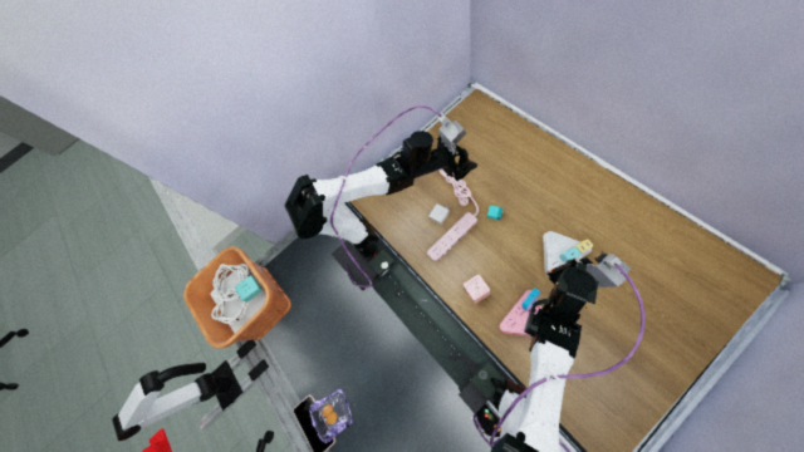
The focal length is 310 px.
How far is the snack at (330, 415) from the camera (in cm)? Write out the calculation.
True size ≈ 11.4 cm
Edges: (312, 425), (349, 407)
Size in pixels = sqrt((349 - 312)^2 + (425 - 407)^2) = 41 px
Depth = focal length * true size / size in pixels = 310 * 11.4 / 41 = 86.2 cm
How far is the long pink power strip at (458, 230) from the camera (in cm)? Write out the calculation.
True size ≈ 22.6 cm
Edges: (431, 258), (477, 212)
Size in pixels = sqrt((477 - 431)^2 + (258 - 212)^2) = 65 px
Depth = focal length * true size / size in pixels = 310 * 22.6 / 65 = 107.8 cm
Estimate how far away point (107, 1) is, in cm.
50.7
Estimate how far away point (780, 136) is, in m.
0.64
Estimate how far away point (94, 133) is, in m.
0.61
